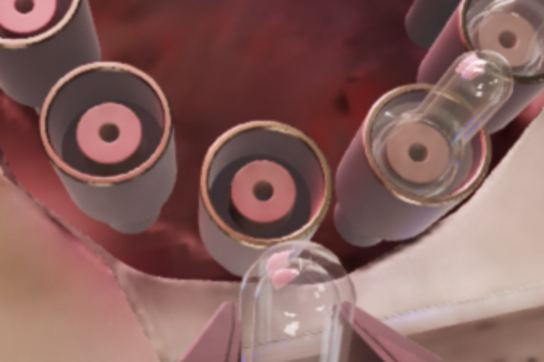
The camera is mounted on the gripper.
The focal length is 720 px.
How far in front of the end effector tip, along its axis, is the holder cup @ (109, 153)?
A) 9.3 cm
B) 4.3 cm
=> A) 9.3 cm
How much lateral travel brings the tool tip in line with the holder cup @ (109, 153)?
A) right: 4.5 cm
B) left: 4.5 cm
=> B) left: 4.5 cm
